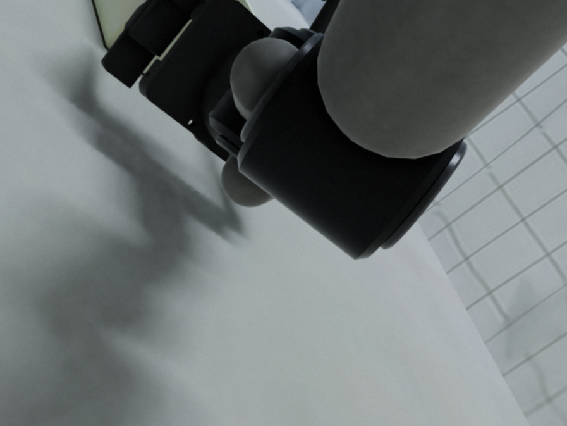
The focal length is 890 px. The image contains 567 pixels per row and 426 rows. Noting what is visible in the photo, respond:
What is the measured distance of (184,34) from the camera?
0.433 m

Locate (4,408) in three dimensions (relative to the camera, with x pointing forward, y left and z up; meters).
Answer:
(0.275, 0.087, -0.061)

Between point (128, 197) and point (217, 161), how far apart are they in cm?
13.5

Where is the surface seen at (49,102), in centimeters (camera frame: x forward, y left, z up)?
(43.7, 11.5, 5.5)

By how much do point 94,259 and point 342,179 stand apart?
0.140m

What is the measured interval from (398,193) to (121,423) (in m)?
0.130

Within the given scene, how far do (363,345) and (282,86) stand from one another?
301mm

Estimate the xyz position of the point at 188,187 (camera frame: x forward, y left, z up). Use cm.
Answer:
(50.0, 5.4, 1.5)

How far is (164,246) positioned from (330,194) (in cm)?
16.7

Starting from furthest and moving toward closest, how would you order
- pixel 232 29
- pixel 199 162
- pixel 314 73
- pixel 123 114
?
pixel 199 162 > pixel 123 114 > pixel 232 29 > pixel 314 73

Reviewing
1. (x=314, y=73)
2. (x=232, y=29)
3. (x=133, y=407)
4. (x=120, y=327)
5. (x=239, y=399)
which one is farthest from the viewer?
(x=232, y=29)

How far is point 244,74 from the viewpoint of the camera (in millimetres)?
296

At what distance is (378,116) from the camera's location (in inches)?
9.72

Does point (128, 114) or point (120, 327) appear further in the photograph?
point (128, 114)

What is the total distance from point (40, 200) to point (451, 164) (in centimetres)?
17.8

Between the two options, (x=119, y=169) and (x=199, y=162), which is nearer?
(x=119, y=169)

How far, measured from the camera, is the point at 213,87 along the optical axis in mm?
435

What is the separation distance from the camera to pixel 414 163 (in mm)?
274

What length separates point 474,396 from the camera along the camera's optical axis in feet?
2.147

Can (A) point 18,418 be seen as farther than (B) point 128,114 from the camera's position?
No

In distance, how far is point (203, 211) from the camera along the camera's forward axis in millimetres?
494

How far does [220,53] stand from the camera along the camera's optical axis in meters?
0.442

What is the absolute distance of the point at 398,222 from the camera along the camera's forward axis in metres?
0.279
